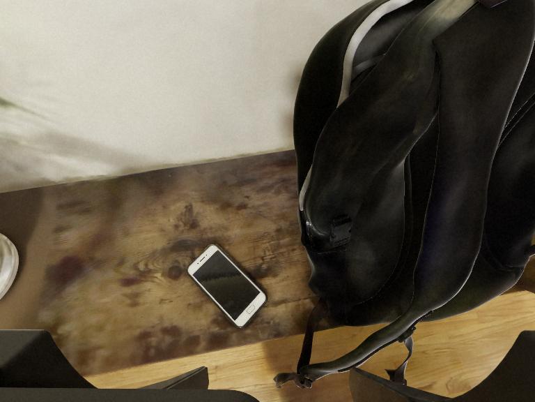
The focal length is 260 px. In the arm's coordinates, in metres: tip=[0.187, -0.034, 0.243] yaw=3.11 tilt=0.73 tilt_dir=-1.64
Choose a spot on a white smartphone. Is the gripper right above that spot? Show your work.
White smartphone: at (216, 273)
Spot straight below the gripper: (272, 337)
Error right in the picture ≈ -0.094 m
Error up in the picture ≈ 0.097 m
Picture right, in the arm's axes = (cos(yaw), sin(yaw)) = (cos(3.11), sin(3.11)) = (-1.000, 0.032)
Picture up, in the arm's axes = (-sin(yaw), cos(yaw)) = (-0.032, -1.000)
Move = error right × picture right + error up × picture up = -0.094 × (-1.000, 0.032) + 0.097 × (-0.032, -1.000) = (0.091, -0.100) m
New position = tip + move = (0.187, -0.034) + (0.091, -0.100) = (0.278, -0.134) m
Distance to move = √(0.091² + (-0.100)²) = 0.135 m
Lined up (within 0.02 m)? 0.135 ≥ 0.02, so no
